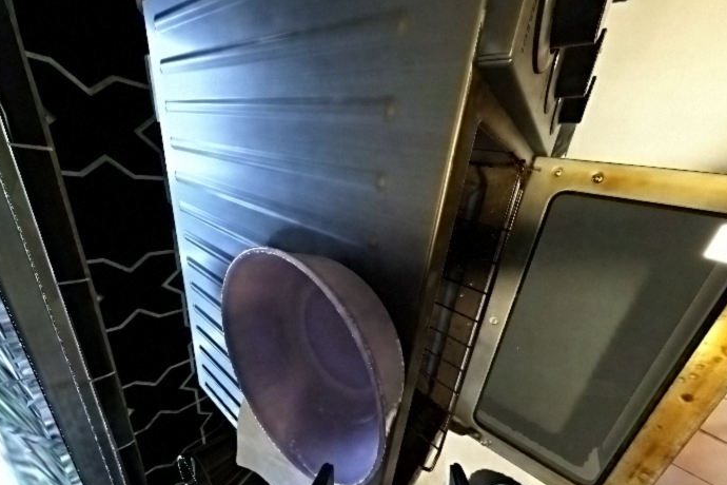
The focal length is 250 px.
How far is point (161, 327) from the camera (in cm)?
41.2
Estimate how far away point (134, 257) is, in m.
0.355
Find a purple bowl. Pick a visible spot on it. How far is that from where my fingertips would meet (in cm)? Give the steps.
Where the fingertips would meet: at (391, 479), depth: about 7.4 cm
Purple bowl: at (335, 356), depth: about 15.3 cm
Ahead = object depth - fingertip depth = 15.3 - 7.4 = 7.9 cm
Right of the fingertips: about -3.6 cm
Down from the fingertips: about -0.9 cm
Straight-line distance = sqrt(ahead^2 + right^2 + down^2) = sqrt(7.9^2 + (-3.6)^2 + (-0.9)^2) = 8.7 cm
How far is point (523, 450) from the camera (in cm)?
30.3
